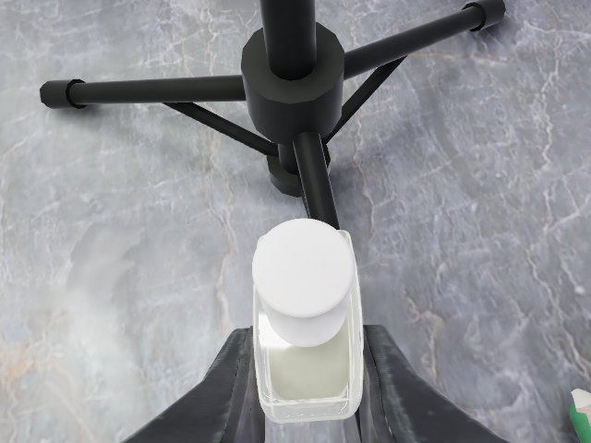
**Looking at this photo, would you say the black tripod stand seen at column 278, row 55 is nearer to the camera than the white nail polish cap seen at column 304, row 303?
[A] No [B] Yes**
A

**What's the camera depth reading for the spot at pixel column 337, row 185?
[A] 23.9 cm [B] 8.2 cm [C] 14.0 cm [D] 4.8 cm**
A

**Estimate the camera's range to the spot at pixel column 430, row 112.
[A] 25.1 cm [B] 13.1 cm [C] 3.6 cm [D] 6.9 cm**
A

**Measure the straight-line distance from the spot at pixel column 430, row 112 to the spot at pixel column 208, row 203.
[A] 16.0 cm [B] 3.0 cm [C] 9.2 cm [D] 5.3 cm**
C

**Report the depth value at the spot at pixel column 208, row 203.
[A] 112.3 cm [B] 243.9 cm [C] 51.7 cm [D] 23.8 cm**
D

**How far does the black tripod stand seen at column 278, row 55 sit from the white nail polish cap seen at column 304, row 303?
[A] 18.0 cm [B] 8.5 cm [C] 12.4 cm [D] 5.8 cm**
B

